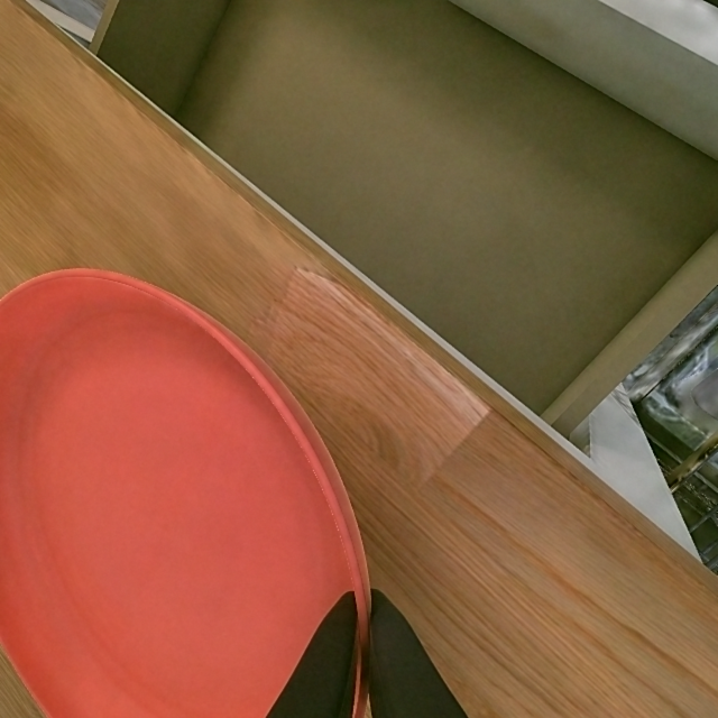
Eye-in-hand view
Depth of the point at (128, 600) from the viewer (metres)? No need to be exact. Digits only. 0.21
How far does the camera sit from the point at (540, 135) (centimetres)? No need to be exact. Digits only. 35
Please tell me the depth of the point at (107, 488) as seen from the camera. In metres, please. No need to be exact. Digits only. 0.21
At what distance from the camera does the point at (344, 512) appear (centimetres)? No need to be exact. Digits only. 13
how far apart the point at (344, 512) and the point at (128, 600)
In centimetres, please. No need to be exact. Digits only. 14
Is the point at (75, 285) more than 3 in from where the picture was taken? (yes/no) Yes.
